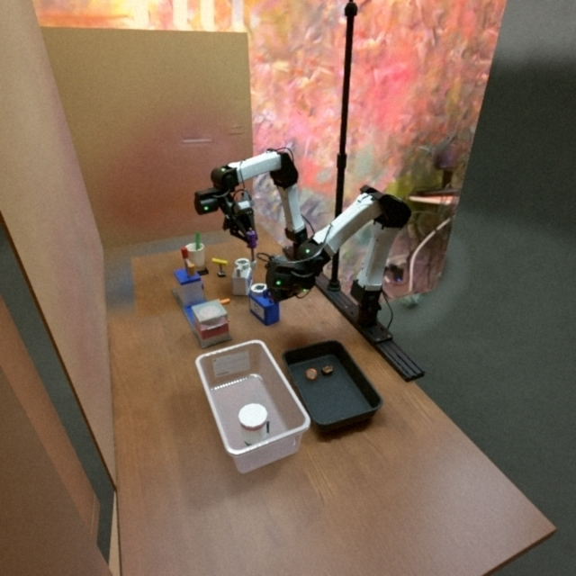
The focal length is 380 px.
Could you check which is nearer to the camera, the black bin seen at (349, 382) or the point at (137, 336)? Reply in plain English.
That's the black bin seen at (349, 382).
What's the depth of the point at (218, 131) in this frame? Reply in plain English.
170.0 centimeters, roughly.
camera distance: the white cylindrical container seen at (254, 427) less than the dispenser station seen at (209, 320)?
Yep.
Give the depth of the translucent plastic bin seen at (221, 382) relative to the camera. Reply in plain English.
The depth is 102.6 centimeters.
